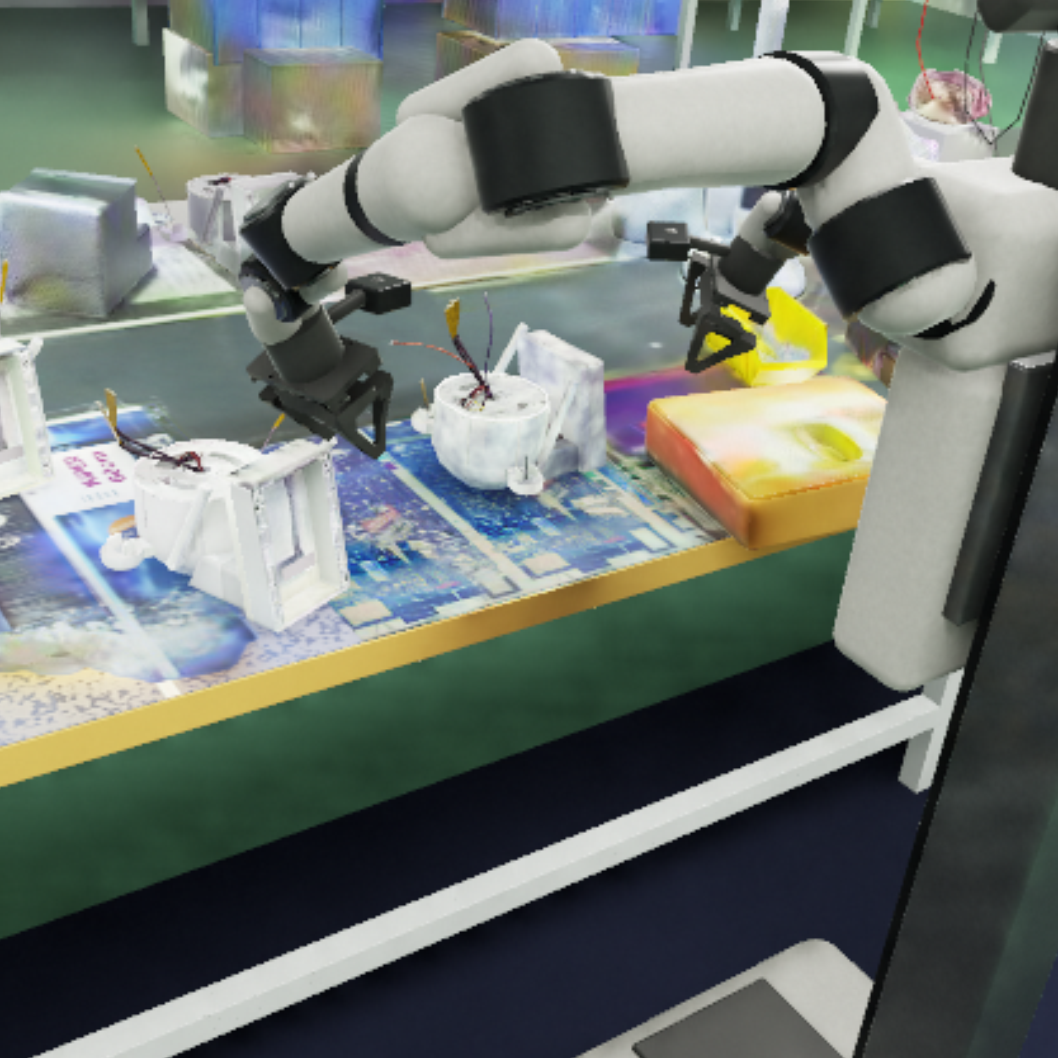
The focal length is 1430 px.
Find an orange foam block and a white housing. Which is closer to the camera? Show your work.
Orange foam block: at (757, 442), depth: about 156.0 cm
White housing: at (293, 559), depth: about 129.9 cm
Compare the depths: 129.9 < 156.0
Answer: white housing
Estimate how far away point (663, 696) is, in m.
2.51
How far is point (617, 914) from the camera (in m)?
2.04
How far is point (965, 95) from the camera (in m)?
2.38
